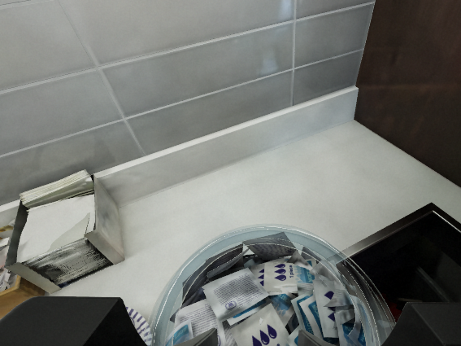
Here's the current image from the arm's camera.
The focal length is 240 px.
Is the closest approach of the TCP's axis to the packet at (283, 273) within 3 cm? No
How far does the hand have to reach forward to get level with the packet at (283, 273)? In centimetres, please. 11.4 cm
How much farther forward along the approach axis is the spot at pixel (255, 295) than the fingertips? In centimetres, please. 8.6 cm
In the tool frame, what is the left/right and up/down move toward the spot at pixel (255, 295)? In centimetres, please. Left: 0.1 cm and down: 5.3 cm
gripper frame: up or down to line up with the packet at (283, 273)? Down
